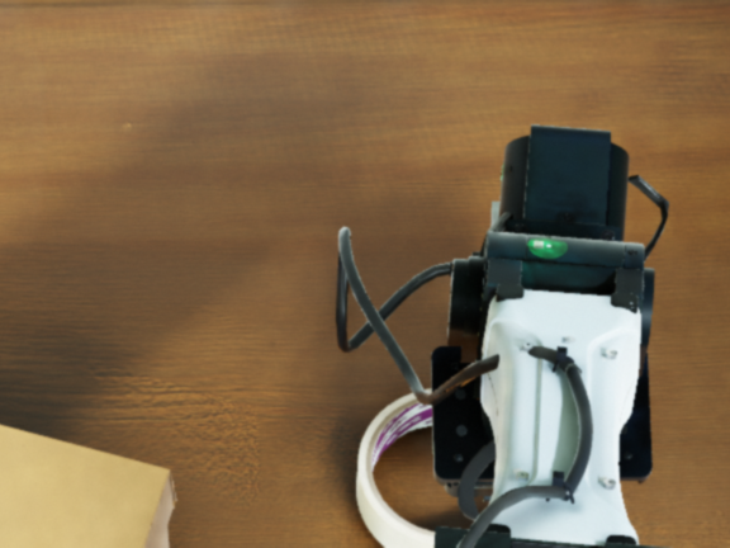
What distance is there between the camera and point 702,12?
199.1cm

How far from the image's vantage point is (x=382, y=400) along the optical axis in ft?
6.16

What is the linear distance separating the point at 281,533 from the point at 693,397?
220 mm

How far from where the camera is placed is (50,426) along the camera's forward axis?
186.7 cm

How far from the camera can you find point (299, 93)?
6.441ft

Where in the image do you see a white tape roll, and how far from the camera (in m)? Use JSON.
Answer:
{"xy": [388, 535], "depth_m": 1.817}

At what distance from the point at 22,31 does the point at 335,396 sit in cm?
27.2

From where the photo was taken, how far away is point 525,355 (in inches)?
59.79

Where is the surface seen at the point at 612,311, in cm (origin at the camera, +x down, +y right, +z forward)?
(1.5, 10.2, 154.8)

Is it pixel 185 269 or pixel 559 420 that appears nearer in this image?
pixel 559 420

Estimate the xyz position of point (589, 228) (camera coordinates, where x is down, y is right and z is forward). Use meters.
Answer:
(-0.020, 0.099, 1.650)

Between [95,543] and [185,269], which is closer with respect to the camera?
[95,543]

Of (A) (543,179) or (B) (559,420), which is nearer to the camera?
(B) (559,420)

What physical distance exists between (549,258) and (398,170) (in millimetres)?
367

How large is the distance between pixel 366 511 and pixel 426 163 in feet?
0.70

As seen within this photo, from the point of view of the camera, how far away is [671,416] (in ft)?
6.15

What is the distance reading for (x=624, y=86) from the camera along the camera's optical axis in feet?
6.46

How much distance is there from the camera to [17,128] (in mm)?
1950
